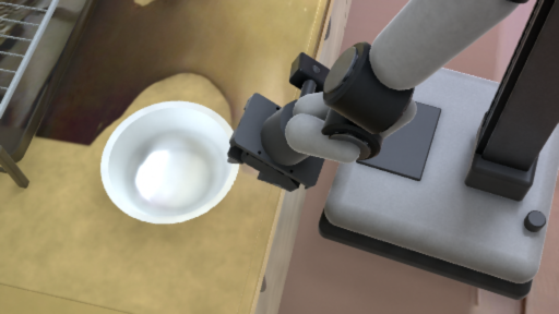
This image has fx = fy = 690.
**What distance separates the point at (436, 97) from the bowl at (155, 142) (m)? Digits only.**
0.90

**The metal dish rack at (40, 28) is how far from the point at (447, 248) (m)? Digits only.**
0.95

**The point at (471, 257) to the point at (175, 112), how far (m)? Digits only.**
0.82

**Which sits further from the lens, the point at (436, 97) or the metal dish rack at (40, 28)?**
point at (436, 97)

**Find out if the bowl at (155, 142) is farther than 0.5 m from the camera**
yes

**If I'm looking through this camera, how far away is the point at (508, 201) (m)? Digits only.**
1.49

